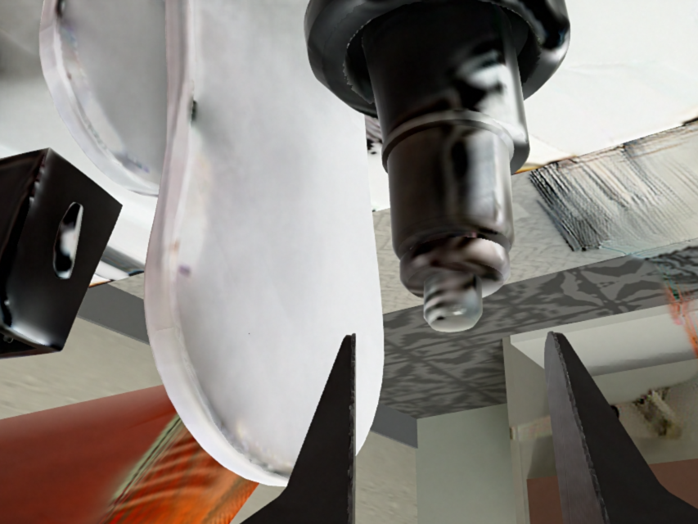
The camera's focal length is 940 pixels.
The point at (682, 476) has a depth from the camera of 1600 millimeters.
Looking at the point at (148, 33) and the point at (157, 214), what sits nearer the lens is the point at (157, 214).
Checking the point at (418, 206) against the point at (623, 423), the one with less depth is the point at (418, 206).
